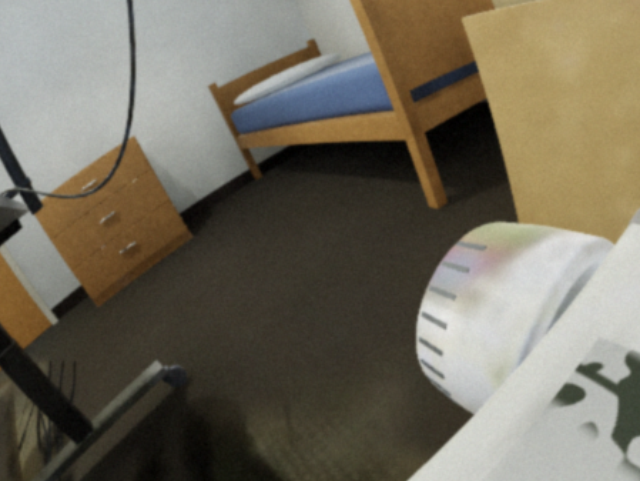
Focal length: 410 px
I want the one farther from the camera, the spot at (x=493, y=66) or the spot at (x=331, y=330). The spot at (x=331, y=330), it's more distant.
What depth does the camera see the spot at (x=123, y=377) at? Roughly 146.5 centimeters.
Kindly provide the distance between the spot at (x=446, y=226) and the spot at (x=81, y=430). Looks like 136.1 centimeters.
hey which is further back, the spot at (x=271, y=313) or the spot at (x=338, y=316) the spot at (x=271, y=313)
Need to know the nearer one: the spot at (x=81, y=430) or the spot at (x=446, y=226). The closer one is the spot at (x=81, y=430).
Between the spot at (x=493, y=66) and the spot at (x=123, y=377), how far is it? Looks like 161.2 centimeters.
